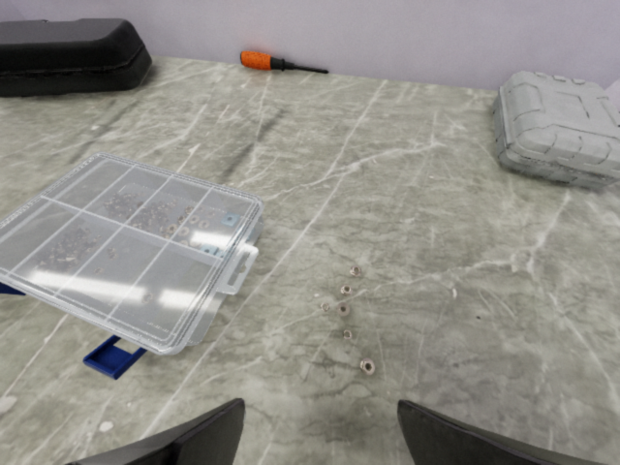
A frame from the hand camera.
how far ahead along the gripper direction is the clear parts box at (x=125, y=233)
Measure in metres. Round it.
Roughly 0.08 m.
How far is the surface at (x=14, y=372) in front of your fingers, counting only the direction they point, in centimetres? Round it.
Roughly 5 cm.
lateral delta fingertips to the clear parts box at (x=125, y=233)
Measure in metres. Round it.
Left by 0.16 m.
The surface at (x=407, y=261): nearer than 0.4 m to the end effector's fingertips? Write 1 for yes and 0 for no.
1
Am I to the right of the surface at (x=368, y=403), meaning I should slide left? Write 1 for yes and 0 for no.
0
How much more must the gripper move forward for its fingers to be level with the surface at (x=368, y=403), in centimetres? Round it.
Roughly 4 cm.
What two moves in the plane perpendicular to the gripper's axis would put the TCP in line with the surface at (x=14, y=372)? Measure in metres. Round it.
Left by 0.23 m; down by 0.04 m.
